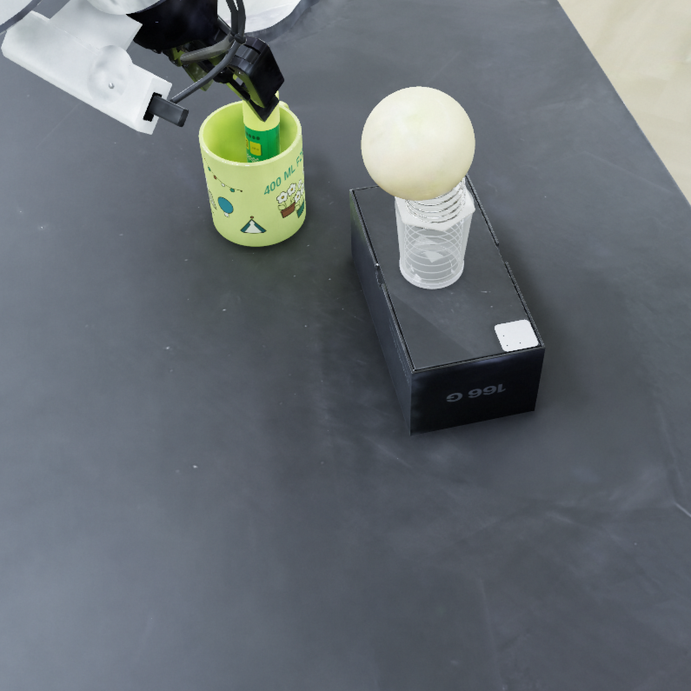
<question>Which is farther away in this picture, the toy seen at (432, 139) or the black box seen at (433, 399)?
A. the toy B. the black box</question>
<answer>B. the black box</answer>
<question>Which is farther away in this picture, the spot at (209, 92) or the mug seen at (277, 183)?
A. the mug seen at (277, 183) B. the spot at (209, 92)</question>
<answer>B. the spot at (209, 92)</answer>
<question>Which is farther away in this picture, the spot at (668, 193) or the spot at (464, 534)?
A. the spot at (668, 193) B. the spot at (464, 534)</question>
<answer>A. the spot at (668, 193)</answer>
